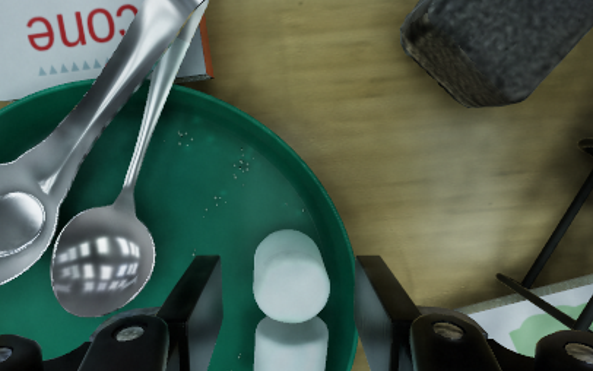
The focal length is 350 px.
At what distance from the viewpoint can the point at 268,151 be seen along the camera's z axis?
0.147 m

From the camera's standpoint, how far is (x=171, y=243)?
154mm

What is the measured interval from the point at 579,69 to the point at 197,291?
0.176 m

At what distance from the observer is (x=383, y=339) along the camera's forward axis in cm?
7.4

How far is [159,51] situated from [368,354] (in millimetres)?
107

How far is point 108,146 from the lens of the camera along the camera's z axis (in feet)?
0.483

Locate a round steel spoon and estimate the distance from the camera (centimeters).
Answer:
(94, 249), 15.1 centimeters

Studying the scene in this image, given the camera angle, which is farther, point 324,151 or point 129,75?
point 324,151

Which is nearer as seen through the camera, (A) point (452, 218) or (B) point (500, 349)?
(B) point (500, 349)

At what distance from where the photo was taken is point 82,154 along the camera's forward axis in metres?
0.131

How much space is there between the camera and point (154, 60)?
112mm

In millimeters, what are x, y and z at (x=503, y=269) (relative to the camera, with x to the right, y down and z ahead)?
(95, 38, 164)

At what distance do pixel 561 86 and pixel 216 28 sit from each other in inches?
5.90

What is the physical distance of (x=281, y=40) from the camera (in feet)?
0.479

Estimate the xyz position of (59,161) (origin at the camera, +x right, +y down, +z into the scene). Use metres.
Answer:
(-0.096, -0.010, 0.138)

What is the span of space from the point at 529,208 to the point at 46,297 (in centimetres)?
22.2

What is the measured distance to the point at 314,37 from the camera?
0.146 m

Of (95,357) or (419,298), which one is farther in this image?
(419,298)
